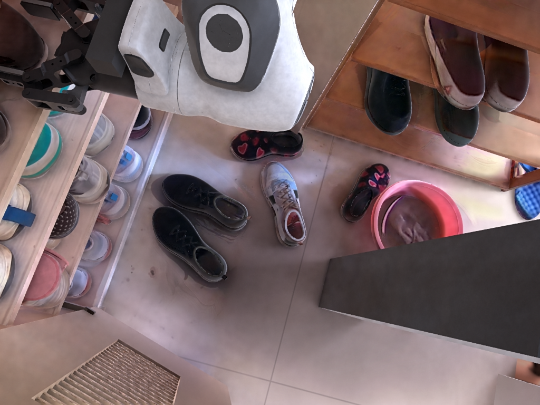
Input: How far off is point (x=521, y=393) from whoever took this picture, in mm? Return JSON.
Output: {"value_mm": 1059}
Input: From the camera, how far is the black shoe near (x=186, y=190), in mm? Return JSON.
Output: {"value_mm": 1051}
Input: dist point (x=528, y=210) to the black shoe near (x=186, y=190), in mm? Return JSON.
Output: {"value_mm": 1050}
